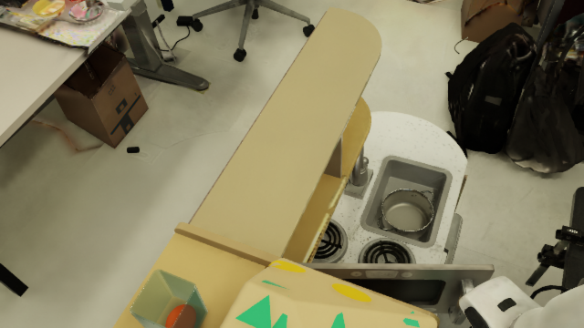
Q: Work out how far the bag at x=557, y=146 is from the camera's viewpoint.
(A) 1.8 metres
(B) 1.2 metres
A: (A)
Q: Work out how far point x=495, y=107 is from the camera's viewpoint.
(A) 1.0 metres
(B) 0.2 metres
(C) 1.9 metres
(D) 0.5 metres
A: (C)
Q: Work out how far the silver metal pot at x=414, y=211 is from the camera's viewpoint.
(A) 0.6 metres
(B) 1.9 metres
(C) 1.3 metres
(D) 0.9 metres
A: (C)
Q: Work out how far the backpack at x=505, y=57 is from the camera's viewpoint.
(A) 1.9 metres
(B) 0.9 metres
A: (A)
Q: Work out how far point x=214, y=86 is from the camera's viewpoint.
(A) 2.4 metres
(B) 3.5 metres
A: (A)
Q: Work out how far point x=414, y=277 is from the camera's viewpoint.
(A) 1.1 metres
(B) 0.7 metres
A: (B)
